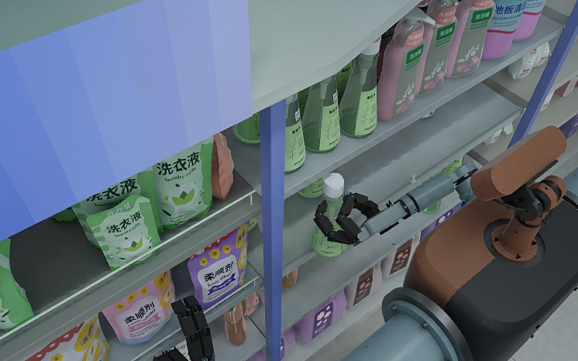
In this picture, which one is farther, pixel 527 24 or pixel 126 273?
pixel 527 24

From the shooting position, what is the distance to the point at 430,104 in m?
1.197

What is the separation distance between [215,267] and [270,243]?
0.134 metres

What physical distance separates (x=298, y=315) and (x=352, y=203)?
0.565m

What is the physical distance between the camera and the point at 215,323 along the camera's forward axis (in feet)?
4.882

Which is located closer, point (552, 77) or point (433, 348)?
point (433, 348)

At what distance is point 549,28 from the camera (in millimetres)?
1413

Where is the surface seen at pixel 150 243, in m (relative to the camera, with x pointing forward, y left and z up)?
(0.886, 0.230, -0.105)

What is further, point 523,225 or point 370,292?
point 370,292

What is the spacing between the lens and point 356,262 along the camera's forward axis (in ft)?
5.330

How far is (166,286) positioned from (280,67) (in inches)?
22.43

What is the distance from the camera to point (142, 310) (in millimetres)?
1046

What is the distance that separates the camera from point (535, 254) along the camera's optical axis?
805 millimetres

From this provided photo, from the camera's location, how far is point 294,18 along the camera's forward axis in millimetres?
788

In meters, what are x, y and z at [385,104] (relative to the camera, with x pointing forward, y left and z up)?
(1.114, -0.201, 0.159)

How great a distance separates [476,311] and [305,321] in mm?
1012

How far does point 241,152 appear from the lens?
1081 mm

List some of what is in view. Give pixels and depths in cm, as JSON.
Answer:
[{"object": "green pouch", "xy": [118, 246], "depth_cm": 84.2}, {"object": "blue post", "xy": [275, 197], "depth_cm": 93.6}, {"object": "pink bottle", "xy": [404, 61], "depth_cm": 103.8}]
